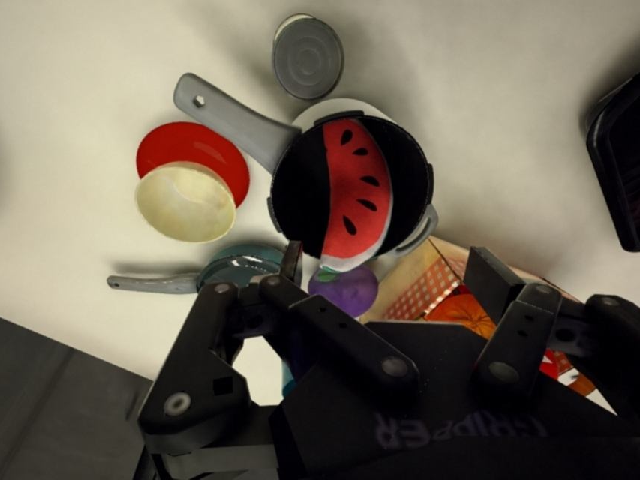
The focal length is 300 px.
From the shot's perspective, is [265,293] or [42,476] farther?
[42,476]

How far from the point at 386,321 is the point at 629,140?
36.9 centimetres

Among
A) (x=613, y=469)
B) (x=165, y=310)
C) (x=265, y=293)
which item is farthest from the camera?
(x=165, y=310)

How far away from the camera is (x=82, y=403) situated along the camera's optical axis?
2.564ft

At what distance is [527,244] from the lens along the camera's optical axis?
387 mm

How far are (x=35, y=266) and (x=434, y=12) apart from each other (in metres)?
0.46

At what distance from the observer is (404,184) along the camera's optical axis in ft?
0.84

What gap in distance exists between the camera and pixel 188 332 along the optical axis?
0.09 meters

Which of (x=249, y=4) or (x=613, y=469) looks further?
(x=249, y=4)

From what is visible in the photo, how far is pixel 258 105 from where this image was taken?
0.25 m

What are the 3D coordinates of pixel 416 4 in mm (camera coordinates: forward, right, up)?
(220, 69, 169)

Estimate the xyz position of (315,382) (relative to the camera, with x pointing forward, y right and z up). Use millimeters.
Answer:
(77, -1, -36)

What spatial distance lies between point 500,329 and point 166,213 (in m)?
0.28

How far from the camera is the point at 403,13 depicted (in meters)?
0.22

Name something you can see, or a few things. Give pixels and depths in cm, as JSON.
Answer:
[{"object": "pale yellow bowl", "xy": [180, 191], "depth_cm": 28.2}, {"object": "tin can", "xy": [301, 67], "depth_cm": 18.2}, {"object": "watermelon plush toy", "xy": [358, 211], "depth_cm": 21.7}]

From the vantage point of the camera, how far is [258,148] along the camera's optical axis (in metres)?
0.20

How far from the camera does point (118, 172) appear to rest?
270mm

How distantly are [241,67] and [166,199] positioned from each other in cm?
13.4
